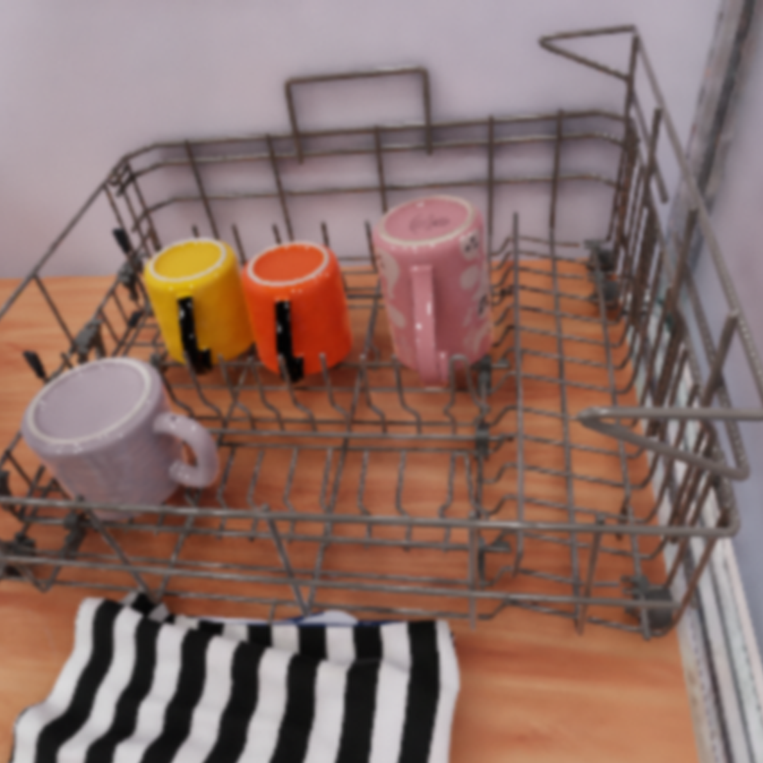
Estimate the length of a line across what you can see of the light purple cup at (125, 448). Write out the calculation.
Actual span ≈ 12.2 cm
Edges: (61, 373), (167, 497)
Span in pixels = √((167 - 61)² + (497 - 373)²) = 163 px
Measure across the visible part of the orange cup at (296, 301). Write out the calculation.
Actual span ≈ 11.6 cm
Edges: (283, 243), (313, 373)
Span in pixels = √((313 - 283)² + (373 - 243)²) = 133 px
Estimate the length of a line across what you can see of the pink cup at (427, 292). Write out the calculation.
Actual span ≈ 8.3 cm
Edges: (385, 301), (488, 281)
Span in pixels = √((488 - 385)² + (301 - 281)²) = 105 px
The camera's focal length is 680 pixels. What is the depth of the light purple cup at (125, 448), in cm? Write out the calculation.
Distance = focal length · actual span / span in pixels = 680 · 12.2 / 163 = 50.9 cm
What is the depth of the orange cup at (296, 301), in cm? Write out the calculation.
Distance = focal length · actual span / span in pixels = 680 · 11.6 / 133 = 59.3 cm
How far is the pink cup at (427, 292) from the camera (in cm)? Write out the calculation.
Distance = focal length · actual span / span in pixels = 680 · 8.3 / 105 = 53.8 cm
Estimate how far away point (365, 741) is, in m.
0.411
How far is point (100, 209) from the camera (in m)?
0.784
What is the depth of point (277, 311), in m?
0.545
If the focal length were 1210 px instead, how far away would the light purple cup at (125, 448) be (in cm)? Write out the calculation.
Distance = focal length · actual span / span in pixels = 1210 · 12.2 / 163 = 90.6 cm
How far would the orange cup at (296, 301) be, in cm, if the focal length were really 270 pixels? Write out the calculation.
Distance = focal length · actual span / span in pixels = 270 · 11.6 / 133 = 23.5 cm
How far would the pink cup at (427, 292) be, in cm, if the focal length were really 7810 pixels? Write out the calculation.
Distance = focal length · actual span / span in pixels = 7810 · 8.3 / 105 = 617.4 cm
